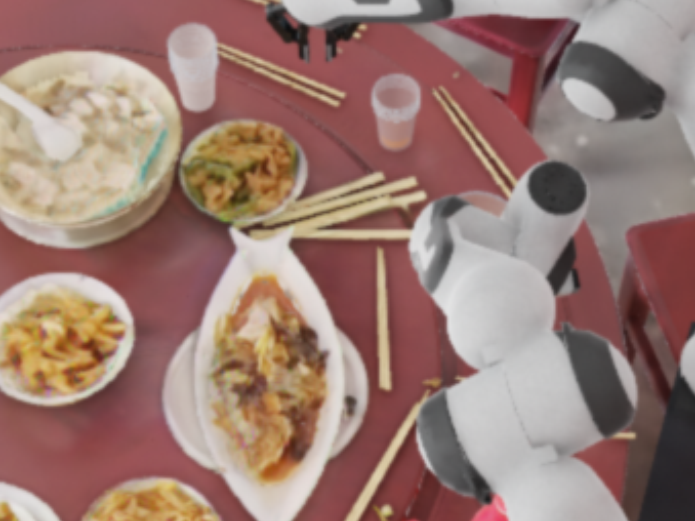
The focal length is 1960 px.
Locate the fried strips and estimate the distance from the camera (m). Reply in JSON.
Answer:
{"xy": [25, 341], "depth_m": 2.521}

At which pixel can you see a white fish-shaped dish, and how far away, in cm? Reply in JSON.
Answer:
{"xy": [263, 507], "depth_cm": 243.8}

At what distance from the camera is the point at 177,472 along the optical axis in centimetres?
249.7

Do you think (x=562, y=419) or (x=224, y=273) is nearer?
(x=562, y=419)

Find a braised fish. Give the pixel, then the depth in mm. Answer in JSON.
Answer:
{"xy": [273, 413], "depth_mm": 2493}

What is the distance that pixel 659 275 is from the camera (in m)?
3.11

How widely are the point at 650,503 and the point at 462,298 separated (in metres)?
0.97

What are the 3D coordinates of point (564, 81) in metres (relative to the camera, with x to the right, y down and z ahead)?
(0.234, -0.193, 2.123)

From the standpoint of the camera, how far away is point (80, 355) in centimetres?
253.4

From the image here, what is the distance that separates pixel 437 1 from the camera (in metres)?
2.20

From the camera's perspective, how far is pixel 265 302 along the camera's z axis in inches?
103.19

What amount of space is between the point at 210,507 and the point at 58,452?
22.4 cm

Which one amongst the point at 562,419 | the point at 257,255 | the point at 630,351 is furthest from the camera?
the point at 630,351

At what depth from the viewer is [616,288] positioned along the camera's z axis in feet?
11.81

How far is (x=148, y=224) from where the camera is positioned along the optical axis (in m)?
2.72

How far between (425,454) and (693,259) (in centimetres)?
132.6

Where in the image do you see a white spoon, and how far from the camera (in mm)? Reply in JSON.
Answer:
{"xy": [62, 144], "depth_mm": 2737}

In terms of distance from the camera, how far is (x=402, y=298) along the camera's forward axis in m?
2.65

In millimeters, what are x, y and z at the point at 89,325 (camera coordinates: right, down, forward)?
(-338, 84, 2552)

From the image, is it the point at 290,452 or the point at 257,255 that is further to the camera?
the point at 257,255

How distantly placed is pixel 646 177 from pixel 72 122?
136.6cm
